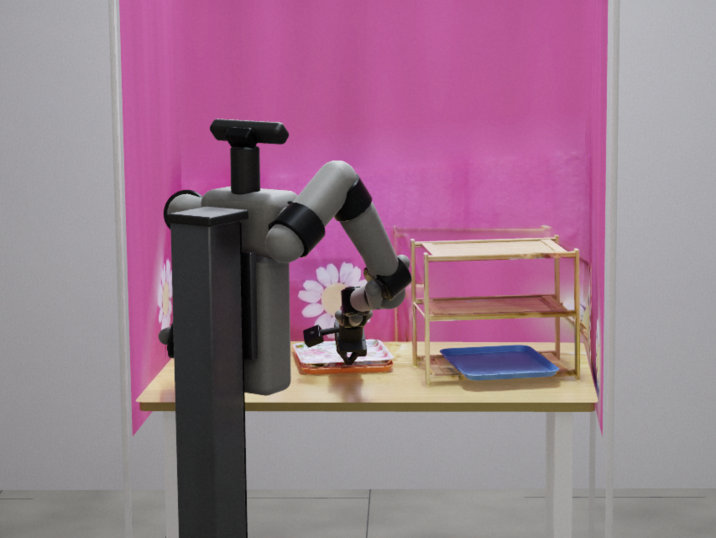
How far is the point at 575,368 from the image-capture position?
14.304 ft

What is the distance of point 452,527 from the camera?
5688 mm

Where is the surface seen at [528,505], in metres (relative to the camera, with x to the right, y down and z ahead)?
(0.536, 0.744, 5.902)

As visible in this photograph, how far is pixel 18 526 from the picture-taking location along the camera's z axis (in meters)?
5.745

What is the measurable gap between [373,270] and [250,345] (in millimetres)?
308

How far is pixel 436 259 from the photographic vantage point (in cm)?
428.0

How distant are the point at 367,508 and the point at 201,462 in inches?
86.00

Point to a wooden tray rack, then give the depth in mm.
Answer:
(488, 252), 4358 mm

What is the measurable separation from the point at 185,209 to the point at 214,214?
20.1 cm

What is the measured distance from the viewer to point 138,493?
6.077m

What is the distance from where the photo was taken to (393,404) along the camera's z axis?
13.664ft

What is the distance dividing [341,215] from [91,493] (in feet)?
8.402

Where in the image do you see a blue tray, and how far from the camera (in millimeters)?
(523, 356), 4505 millimeters

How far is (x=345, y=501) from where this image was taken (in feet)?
19.581

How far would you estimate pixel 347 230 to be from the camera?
3.840 metres

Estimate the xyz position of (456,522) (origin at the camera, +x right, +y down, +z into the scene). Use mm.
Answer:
(300, 774, 5738)

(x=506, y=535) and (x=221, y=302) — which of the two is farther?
(x=506, y=535)

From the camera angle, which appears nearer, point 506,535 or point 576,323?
point 576,323
